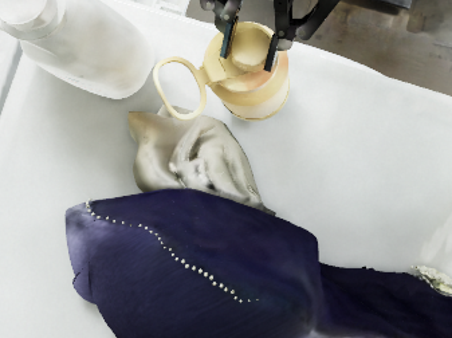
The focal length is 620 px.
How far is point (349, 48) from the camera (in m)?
2.001
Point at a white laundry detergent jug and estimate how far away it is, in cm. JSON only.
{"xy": [77, 30], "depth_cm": 66.7}
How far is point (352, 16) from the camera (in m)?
2.013
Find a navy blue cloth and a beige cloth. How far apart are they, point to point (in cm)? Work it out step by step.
Navy blue cloth: pixel (244, 321), depth ≈ 68.7 cm
Beige cloth: pixel (175, 146), depth ≈ 83.2 cm
Gap across the image ≈ 20.5 cm
Depth gap = 83.2 - 68.7 = 14.5 cm
Straight-line distance = sqrt(gap across the image^2 + depth gap^2) = sqrt(20.5^2 + 14.5^2) = 25.1 cm
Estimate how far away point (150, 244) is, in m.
0.740
